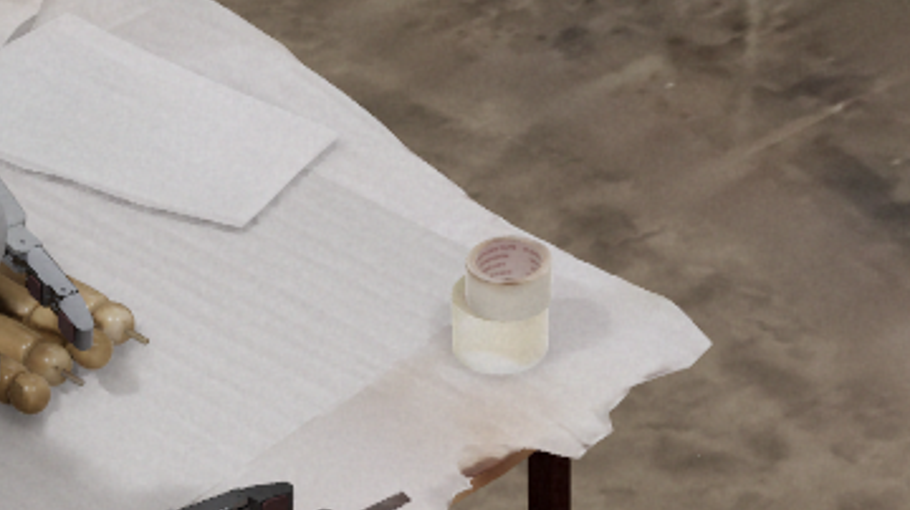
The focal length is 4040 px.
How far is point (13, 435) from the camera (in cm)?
435.1
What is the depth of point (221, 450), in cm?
431.4
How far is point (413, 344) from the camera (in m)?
4.439
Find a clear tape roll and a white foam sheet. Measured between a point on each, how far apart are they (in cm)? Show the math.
Clear tape roll: pixel (501, 306), depth ≈ 433.0 cm
White foam sheet: pixel (163, 150), depth ≈ 473.2 cm
Gap across the image ≈ 43.7 cm
Depth gap = 473.2 − 433.0 = 40.2 cm
Distance = √(gap across the image² + depth gap²) = √(43.7² + 40.2²) = 59.4 cm
